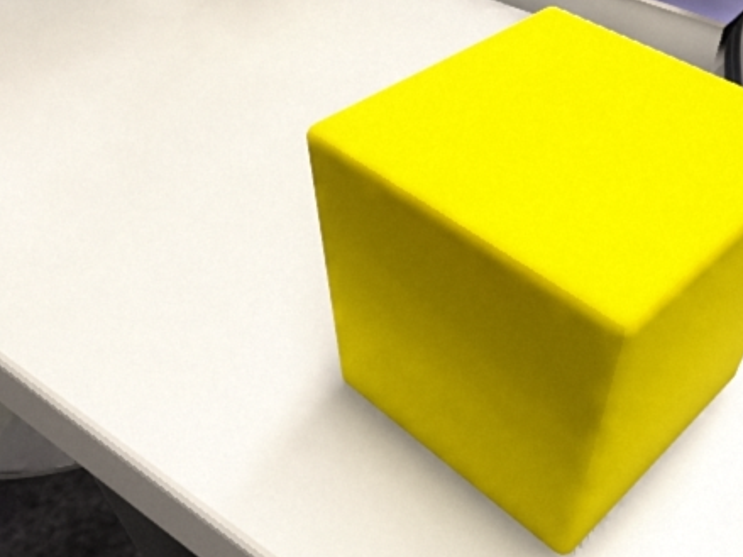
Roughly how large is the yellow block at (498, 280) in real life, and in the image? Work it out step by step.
Physical size ≈ 6.8 cm
Edges: (388, 416), (677, 59)
Size in the image = √((677 - 388)² + (416 - 59)²) = 459 px
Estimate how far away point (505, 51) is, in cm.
10.9
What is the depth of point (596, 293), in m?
0.08
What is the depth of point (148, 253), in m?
0.15
